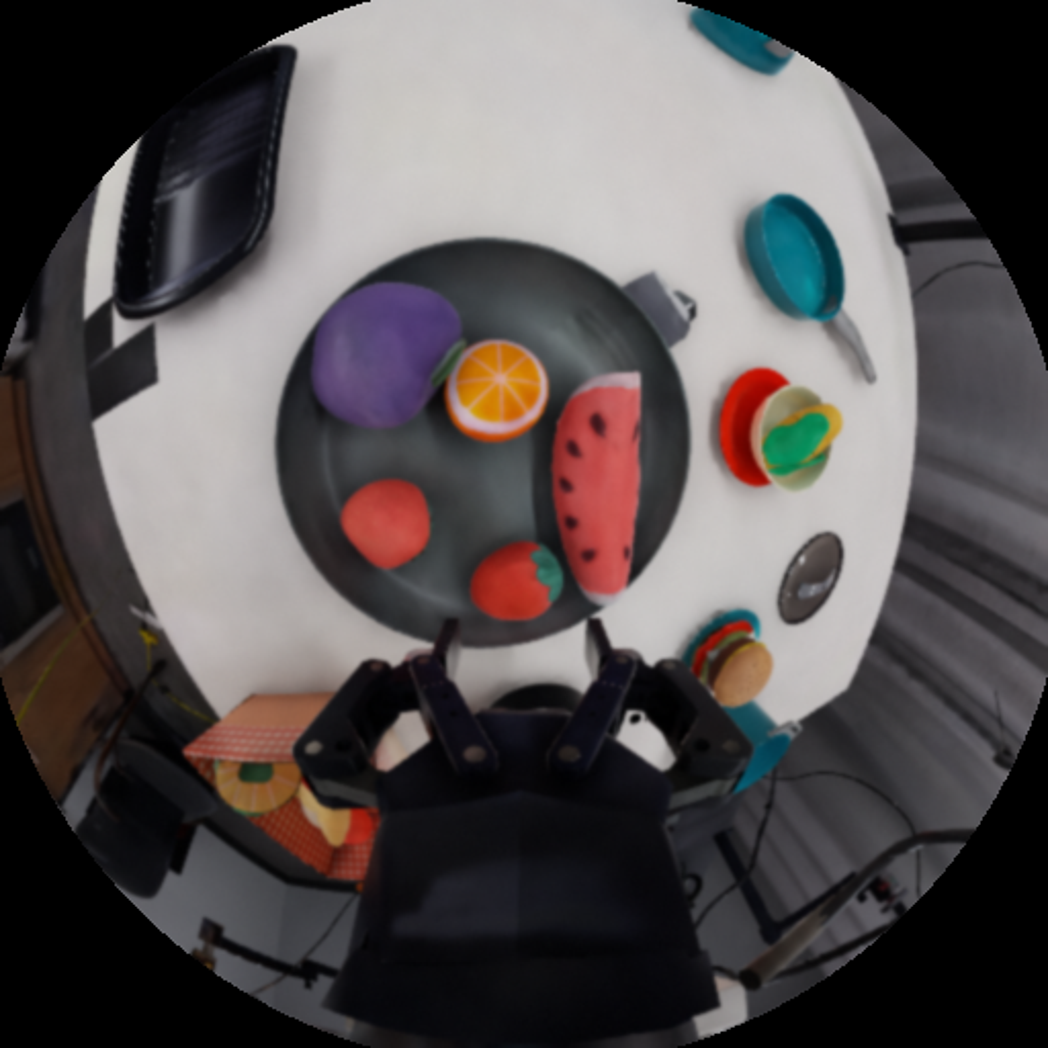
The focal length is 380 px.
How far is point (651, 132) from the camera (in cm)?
16.3
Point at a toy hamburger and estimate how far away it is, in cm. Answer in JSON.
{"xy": [727, 668], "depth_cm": 27.2}
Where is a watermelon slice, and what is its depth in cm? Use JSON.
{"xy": [594, 432], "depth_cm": 18.6}
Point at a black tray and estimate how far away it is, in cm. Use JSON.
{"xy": [220, 244], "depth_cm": 14.7}
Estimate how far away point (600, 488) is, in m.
0.197
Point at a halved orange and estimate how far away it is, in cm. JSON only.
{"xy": [482, 381], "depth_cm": 17.5}
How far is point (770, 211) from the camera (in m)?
0.190
